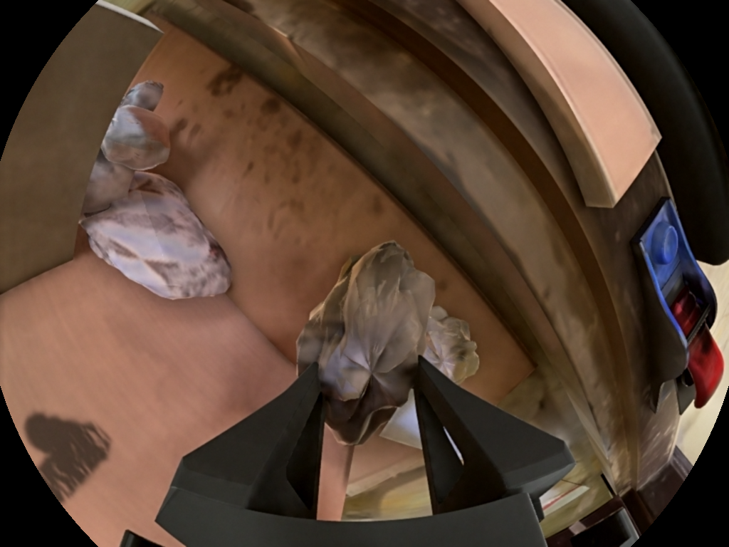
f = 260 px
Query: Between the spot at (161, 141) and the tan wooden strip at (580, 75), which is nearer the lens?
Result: the tan wooden strip at (580, 75)
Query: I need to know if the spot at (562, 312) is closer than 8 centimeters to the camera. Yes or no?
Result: no
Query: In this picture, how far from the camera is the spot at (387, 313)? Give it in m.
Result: around 0.088 meters
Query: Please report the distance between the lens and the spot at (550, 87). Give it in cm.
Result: around 6.1 centimeters
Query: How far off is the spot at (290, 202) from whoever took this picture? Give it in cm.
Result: around 16.0 centimeters
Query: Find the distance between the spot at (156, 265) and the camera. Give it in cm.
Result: around 11.3 centimeters
